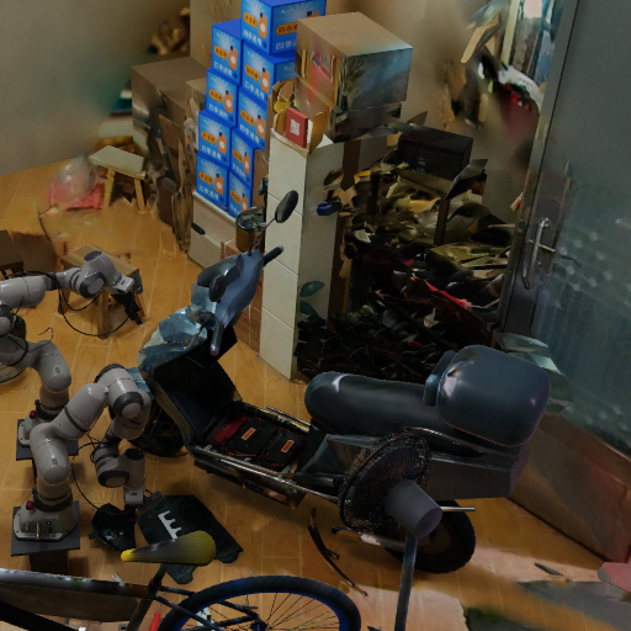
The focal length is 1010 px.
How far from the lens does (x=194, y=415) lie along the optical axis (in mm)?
3890

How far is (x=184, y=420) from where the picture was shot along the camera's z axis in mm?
3817

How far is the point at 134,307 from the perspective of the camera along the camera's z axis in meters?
3.965

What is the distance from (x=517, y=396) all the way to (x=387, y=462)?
2.105 ft

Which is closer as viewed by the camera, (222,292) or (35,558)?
(222,292)

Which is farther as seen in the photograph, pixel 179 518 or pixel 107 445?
pixel 179 518

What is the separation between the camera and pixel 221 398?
4.018m

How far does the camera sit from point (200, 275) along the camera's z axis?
3545 millimetres

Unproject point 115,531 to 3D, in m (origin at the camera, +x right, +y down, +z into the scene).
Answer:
(-0.772, 0.834, 3.887)

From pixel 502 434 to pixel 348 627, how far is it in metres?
0.787

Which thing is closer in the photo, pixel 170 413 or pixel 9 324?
pixel 9 324

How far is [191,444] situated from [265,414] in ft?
1.098

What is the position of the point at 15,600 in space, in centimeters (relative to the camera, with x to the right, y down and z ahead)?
(-86.0, 81.8, 288.8)

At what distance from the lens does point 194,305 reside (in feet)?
11.403

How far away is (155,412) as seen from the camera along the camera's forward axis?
3.972m

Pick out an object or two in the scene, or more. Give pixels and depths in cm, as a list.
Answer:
- bicycle [93,603]: 294.1 cm

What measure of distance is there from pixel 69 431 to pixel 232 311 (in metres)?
0.677

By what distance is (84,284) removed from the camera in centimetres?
377.9
